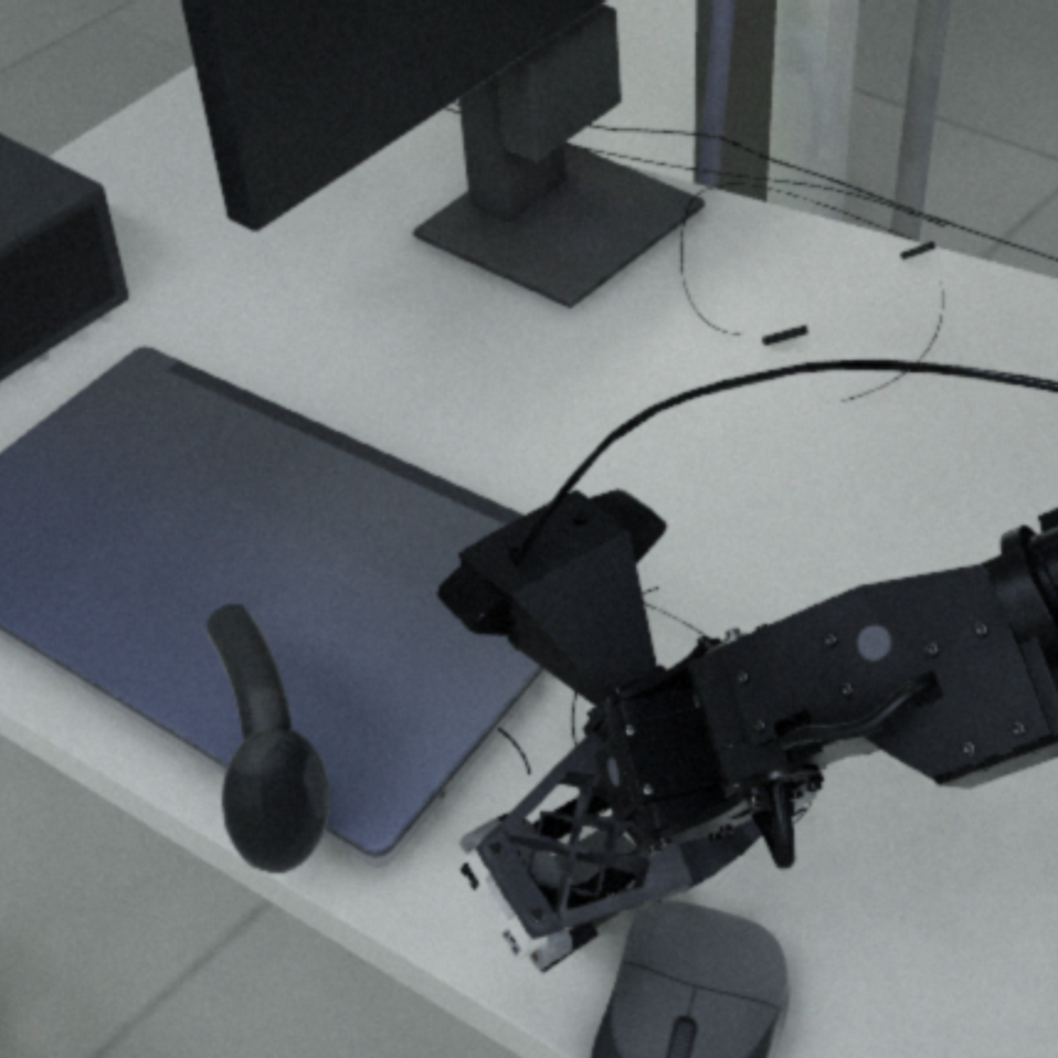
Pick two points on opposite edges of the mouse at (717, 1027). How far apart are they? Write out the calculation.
True span ≈ 7.2 cm
Opposite edges: (611, 994), (779, 1047)
Span in the image = √((779 − 611)² + (1047 − 994)²) = 176 px
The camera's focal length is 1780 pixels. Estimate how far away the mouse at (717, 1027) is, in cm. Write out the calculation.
Distance = focal length × true span / span in the image = 1780 × 7.2 / 176 = 72.8 cm
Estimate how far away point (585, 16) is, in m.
1.10
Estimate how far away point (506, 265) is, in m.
1.16
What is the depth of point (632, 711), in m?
0.63
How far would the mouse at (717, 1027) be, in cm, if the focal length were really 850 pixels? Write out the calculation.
Distance = focal length × true span / span in the image = 850 × 7.2 / 176 = 34.8 cm
